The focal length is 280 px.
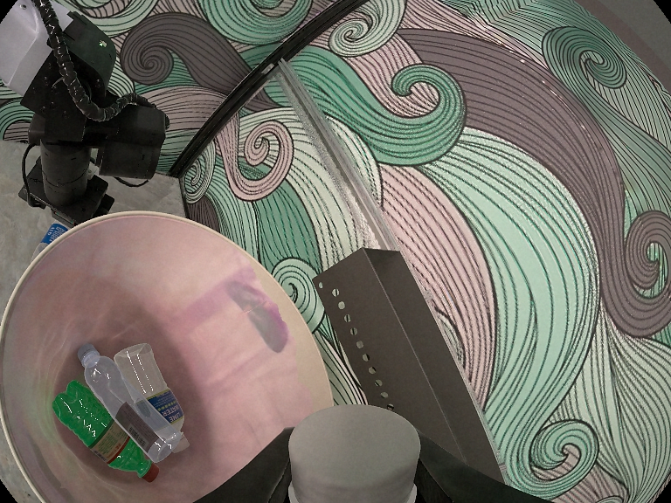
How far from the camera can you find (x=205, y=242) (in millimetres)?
232

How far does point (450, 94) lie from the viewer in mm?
343

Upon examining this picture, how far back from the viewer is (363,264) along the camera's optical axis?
0.787 ft

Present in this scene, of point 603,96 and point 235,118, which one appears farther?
point 235,118

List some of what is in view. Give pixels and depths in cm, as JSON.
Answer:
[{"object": "clear plastic bottle", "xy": [120, 392], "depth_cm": 23.0}, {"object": "green plastic bottle", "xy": [120, 449], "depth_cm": 19.7}, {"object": "bin", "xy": [314, 378], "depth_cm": 25.2}, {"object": "dark grey container", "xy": [404, 354], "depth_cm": 21.7}]

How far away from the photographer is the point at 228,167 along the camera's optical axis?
0.56m

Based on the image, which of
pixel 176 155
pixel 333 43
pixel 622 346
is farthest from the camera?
pixel 176 155

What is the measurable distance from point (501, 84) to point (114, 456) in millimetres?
700

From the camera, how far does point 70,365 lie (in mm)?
233

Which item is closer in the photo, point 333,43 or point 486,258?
point 486,258

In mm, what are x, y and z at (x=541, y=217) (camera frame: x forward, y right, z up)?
(284, 259, 43)

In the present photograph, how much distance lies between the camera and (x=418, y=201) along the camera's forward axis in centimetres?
36.9

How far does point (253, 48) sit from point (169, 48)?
0.577 feet

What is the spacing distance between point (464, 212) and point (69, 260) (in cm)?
41.1

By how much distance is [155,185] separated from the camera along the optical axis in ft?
1.78

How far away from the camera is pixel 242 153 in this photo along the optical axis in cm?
54.6

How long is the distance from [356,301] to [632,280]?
0.36 metres

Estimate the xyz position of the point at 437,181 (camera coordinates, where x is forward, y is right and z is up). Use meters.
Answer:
(0.356, 0.139, 0.096)
